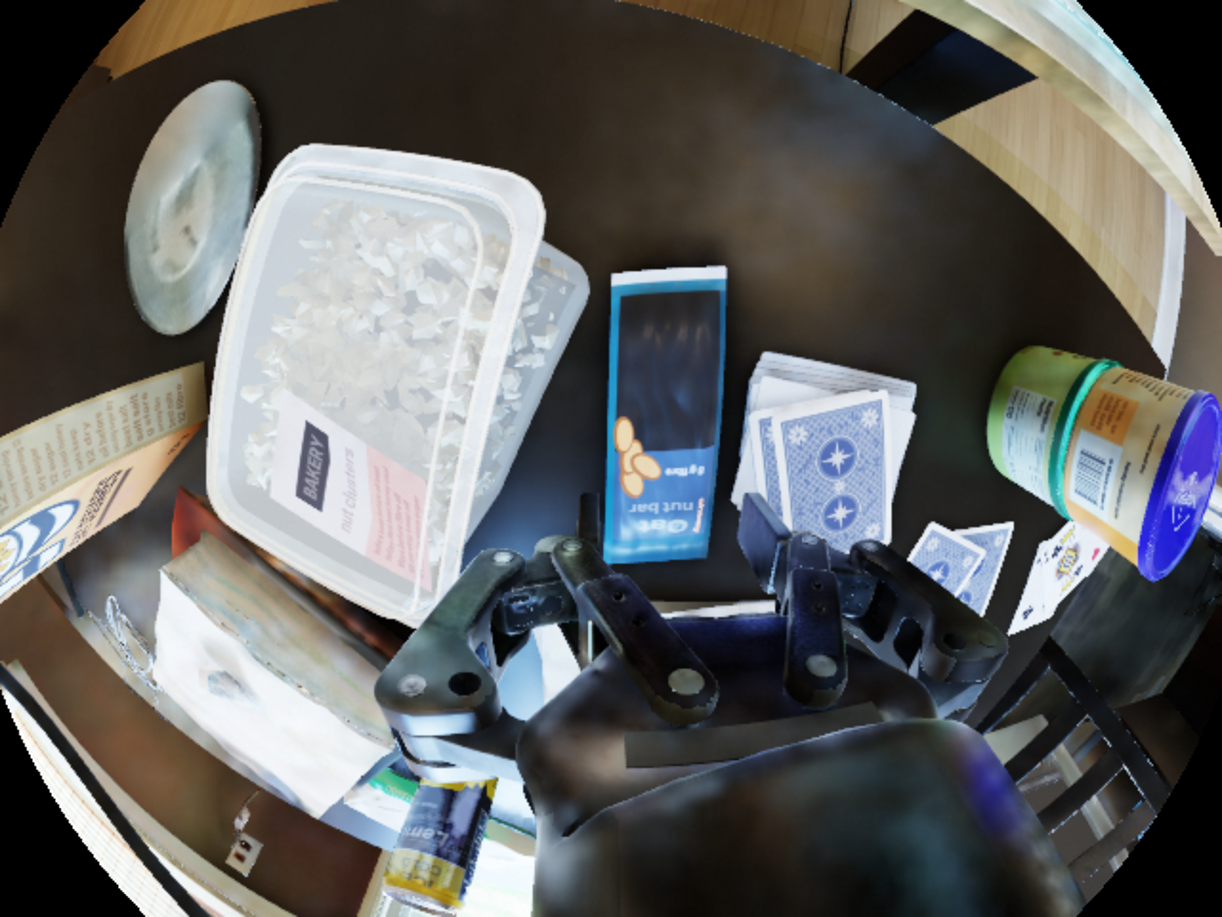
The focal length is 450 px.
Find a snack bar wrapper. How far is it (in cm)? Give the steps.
Location: (652, 476)
Edges: (607, 413), (721, 417)
Apparent size = √((721 − 607)² + (417 − 413)²) = 114 px
Actual size ≈ 5.0 cm
Distance from the camera = focal length × actual size ÷ apparent size = 450 × 5.0 ÷ 114 = 19.7 cm
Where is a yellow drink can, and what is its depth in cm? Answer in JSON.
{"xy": [428, 837], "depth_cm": 20.2}
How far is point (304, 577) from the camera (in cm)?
22.4
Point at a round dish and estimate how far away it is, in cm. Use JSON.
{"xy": [189, 274], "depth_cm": 18.3}
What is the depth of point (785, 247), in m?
0.176
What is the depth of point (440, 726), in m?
0.067
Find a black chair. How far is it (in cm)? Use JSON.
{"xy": [1053, 660], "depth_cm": 44.9}
